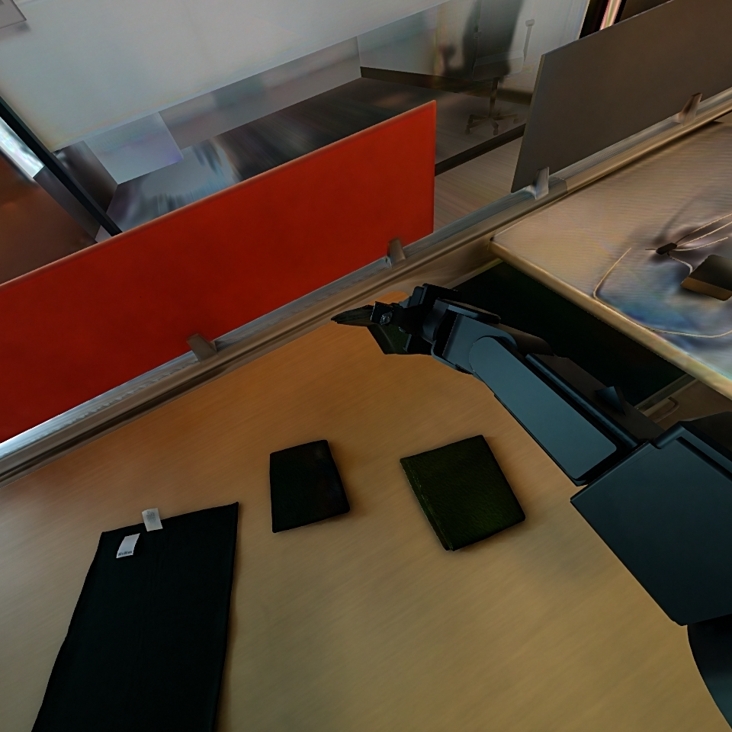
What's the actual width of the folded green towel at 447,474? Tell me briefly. Close to 15.8 centimetres.
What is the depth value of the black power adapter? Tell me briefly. About 62.6 centimetres from the camera.
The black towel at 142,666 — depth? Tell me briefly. About 46.3 centimetres.
